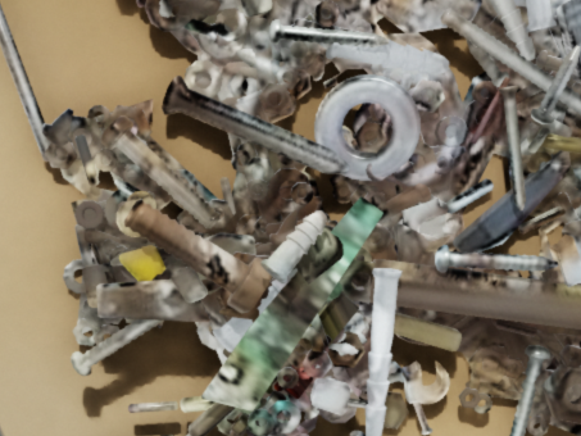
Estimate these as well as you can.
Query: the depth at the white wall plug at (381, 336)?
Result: 7.9 in
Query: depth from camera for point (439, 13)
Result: 8.3 in
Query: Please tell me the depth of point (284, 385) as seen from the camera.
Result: 7.7 in
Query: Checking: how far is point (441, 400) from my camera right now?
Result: 8.8 in
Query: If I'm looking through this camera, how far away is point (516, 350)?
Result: 8.7 in
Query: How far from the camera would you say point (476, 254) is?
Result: 8.0 in
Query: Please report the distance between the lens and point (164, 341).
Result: 8.6 in
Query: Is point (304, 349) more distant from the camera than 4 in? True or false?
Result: true
